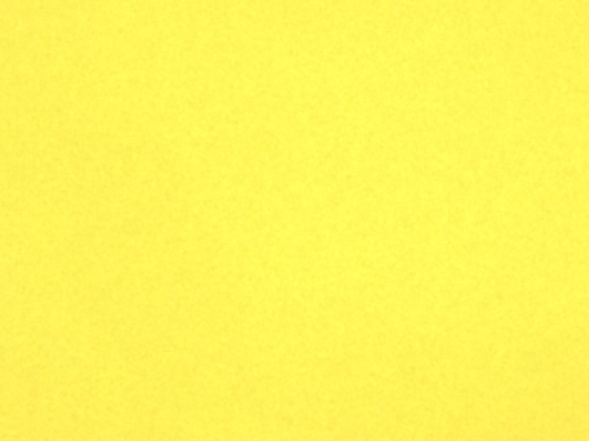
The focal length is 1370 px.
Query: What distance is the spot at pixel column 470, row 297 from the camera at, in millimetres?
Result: 135 millimetres
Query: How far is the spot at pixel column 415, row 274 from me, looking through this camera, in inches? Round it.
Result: 5 inches
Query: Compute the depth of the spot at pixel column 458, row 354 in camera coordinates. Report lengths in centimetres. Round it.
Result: 13 centimetres
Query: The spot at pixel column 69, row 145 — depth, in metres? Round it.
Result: 0.15 metres
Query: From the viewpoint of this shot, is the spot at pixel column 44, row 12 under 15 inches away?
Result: Yes
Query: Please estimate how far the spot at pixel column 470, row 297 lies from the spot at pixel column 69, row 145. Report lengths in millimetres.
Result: 45 millimetres
